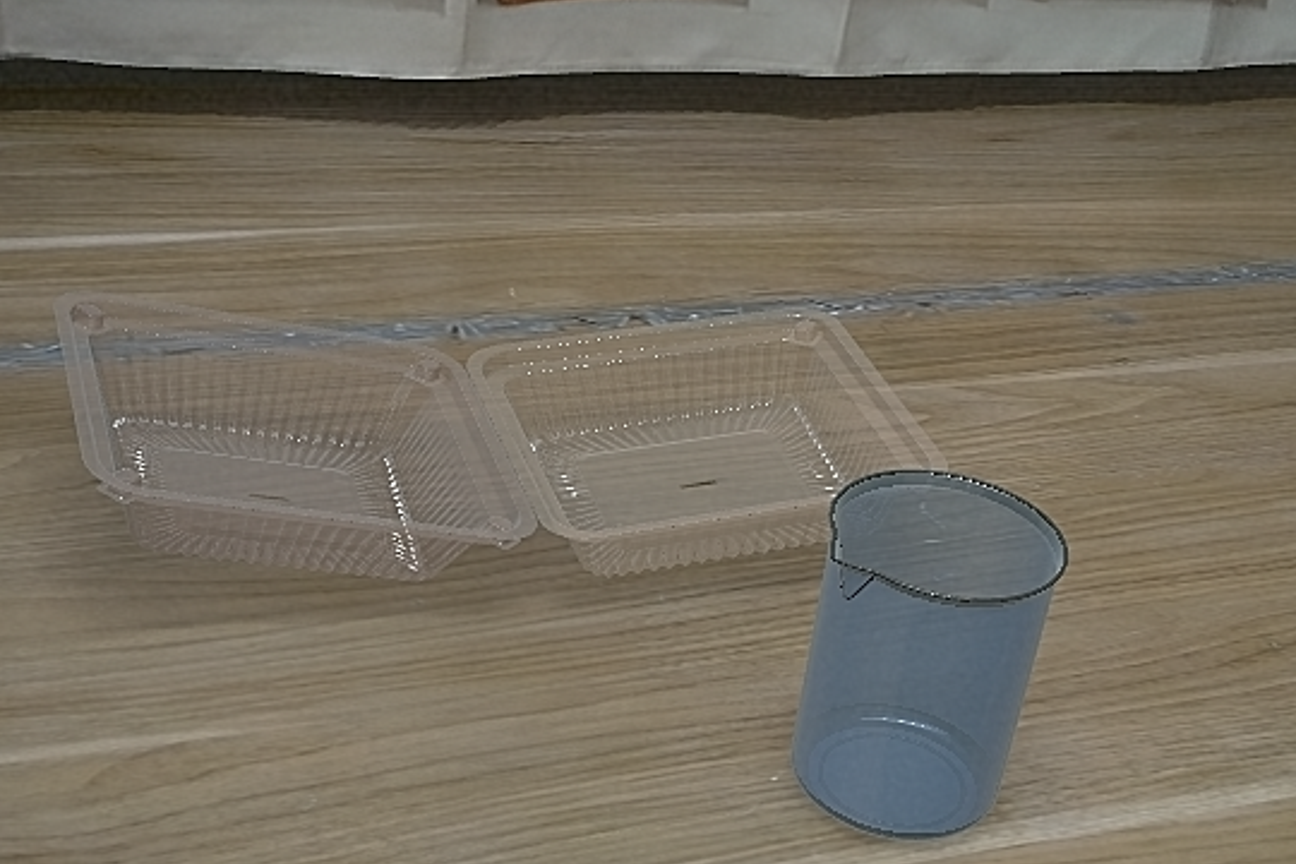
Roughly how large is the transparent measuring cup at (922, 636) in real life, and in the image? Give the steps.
Actual size ≈ 11.5 cm
Opposite edges: (873, 834), (963, 475)
Size in pixels = √((963 - 873)² + (834 - 475)²) = 370 px
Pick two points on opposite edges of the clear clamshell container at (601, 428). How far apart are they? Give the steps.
Actual size ≈ 29.9 cm
Opposite edges: (79, 437), (930, 440)
Size in pixels = √((930 - 79)² + (440 - 437)²) = 851 px
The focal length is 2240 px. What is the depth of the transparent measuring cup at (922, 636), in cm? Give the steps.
Distance = focal length · actual size / size in pixels = 2240 · 11.5 / 370 = 69.6 cm
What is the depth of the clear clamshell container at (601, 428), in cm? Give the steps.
Distance = focal length · actual size / size in pixels = 2240 · 29.9 / 851 = 78.7 cm
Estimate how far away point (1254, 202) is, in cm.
121.1
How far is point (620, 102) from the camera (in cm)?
118.7
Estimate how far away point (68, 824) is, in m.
0.640
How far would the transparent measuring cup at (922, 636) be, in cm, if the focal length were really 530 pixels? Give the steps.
Distance = focal length · actual size / size in pixels = 530 · 11.5 / 370 = 16.5 cm
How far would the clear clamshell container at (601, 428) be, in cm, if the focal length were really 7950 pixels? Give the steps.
Distance = focal length · actual size / size in pixels = 7950 · 29.9 / 851 = 279.3 cm
